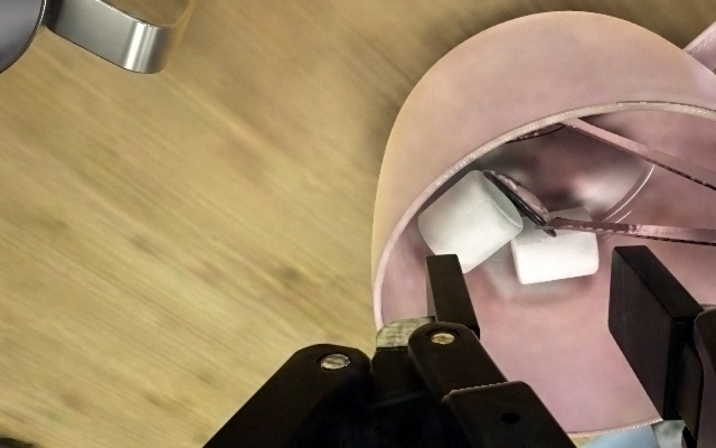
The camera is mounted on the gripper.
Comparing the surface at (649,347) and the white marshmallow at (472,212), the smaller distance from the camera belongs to the surface at (649,347).
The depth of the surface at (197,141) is 28 cm.
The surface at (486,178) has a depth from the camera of 28 cm.
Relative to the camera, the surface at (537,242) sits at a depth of 28 cm.
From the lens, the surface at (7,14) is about 22 cm away.
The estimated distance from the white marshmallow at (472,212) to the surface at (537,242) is 3 cm.
